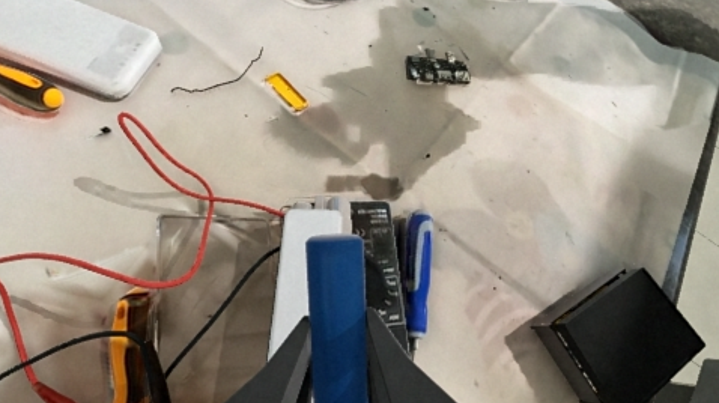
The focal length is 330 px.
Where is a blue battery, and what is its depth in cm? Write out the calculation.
Position in the image: (327, 287)
Opposite edges: (311, 340), (365, 337)
Size in pixels = √((365 − 311)² + (340 − 337)²) = 54 px
Physical size ≈ 1.7 cm
Distance = focal length × physical size / size in pixels = 330 × 1.7 / 54 = 10.4 cm
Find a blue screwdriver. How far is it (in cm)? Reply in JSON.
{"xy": [415, 327], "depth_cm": 21.6}
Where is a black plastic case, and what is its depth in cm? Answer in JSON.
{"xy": [545, 328], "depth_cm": 23.2}
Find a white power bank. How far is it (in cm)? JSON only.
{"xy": [38, 30], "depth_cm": 24.8}
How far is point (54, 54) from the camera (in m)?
0.243
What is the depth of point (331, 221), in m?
0.194
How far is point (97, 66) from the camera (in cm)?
24.6
